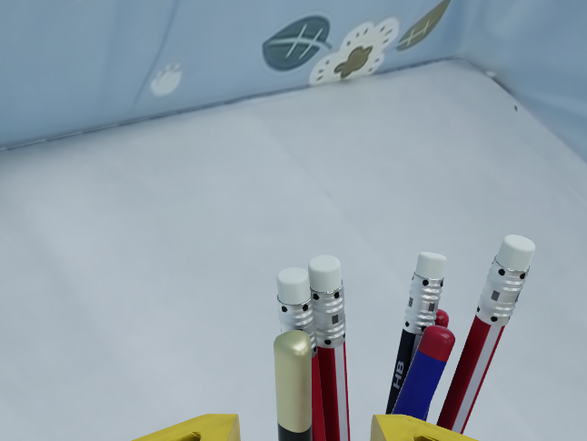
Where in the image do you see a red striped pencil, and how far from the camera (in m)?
[472,375], 0.146 m

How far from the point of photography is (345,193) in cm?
42.3

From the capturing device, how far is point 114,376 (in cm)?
26.2

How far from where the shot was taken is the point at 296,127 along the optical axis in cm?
44.8

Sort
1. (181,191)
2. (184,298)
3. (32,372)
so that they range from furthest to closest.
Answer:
(181,191), (184,298), (32,372)

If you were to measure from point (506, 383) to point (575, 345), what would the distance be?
0.084 m

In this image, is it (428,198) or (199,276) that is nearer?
(199,276)

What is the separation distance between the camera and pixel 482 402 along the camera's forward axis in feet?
1.154

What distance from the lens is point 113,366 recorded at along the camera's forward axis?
0.265 m

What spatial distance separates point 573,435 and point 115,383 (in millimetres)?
262

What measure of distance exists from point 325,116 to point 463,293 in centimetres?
16.1

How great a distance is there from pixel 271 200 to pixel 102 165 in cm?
10.1

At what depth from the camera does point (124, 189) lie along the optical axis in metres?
0.336

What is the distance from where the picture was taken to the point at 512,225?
1.612ft

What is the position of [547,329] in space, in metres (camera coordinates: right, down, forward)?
(0.164, 0.071, 0.424)

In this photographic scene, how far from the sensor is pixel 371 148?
47.4 centimetres

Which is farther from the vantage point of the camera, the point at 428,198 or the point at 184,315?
the point at 428,198

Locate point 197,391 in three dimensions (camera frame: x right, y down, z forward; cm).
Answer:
(-4.2, 7.5, 27.5)
